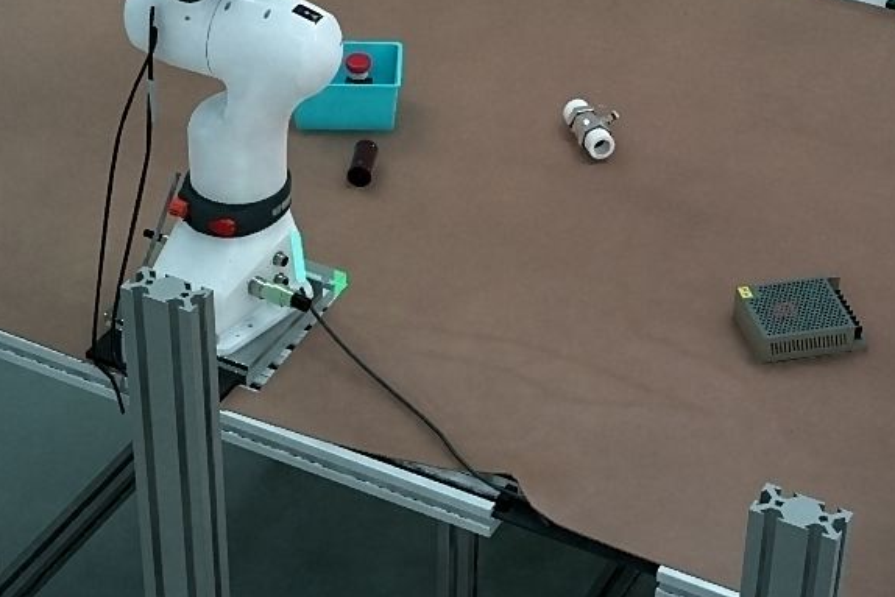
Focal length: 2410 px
The Euclidean distance from the dark brown cylinder at [360, 156] to the pipe fitting at [585, 127] measures 0.3 m.
